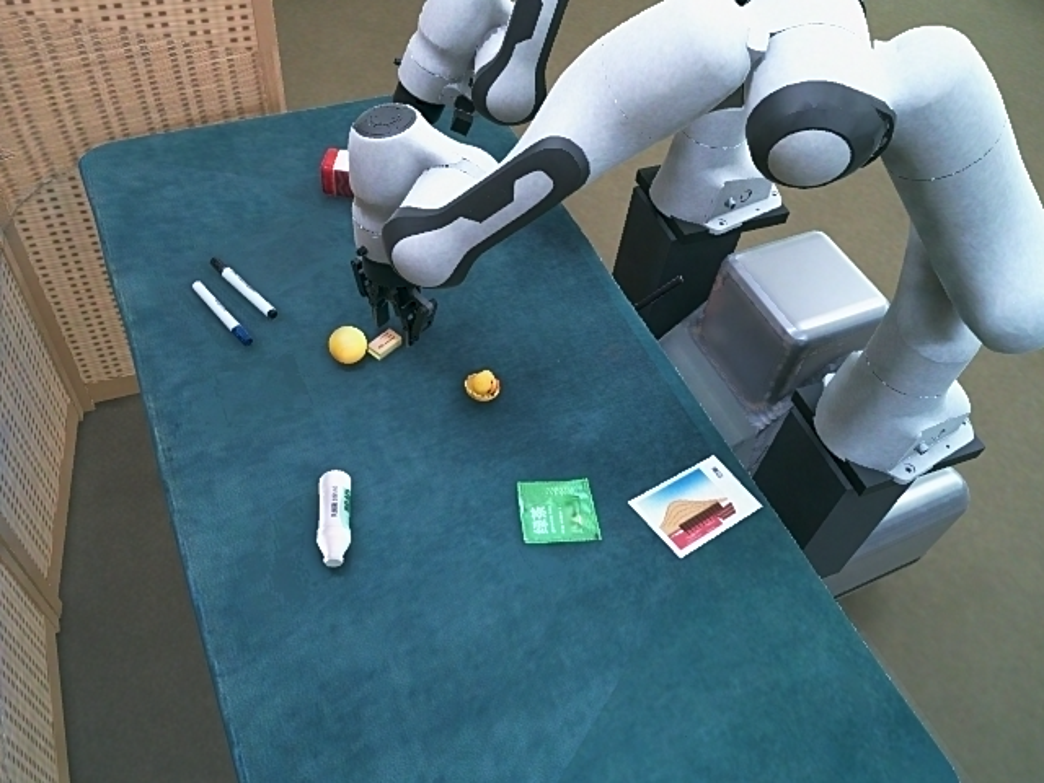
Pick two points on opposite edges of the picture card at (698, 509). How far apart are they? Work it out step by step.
Physical span: about 9.4 cm
Opposite edges: (677, 476), (715, 536)
Span in pixels = sqrt((715 - 677)^2 + (536 - 476)^2) = 71 px
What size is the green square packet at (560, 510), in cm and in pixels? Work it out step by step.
Physical span: about 9.3 cm
Opposite edges: (520, 513), (593, 509)
Span in pixels = sqrt((593 - 520)^2 + (513 - 509)^2) = 73 px
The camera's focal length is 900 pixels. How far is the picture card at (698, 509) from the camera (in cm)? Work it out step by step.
Depth = focal length * physical span / span in pixels = 900 * 9.4 / 71 = 119.2 cm
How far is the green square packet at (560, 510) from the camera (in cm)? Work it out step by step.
Depth = focal length * physical span / span in pixels = 900 * 9.3 / 73 = 114.7 cm
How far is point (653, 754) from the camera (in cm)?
94.9
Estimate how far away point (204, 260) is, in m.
1.327
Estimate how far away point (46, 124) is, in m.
1.487
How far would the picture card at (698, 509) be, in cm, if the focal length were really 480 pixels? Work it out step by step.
Depth = focal length * physical span / span in pixels = 480 * 9.4 / 71 = 63.5 cm
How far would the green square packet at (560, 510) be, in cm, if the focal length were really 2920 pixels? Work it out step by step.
Depth = focal length * physical span / span in pixels = 2920 * 9.3 / 73 = 372.0 cm
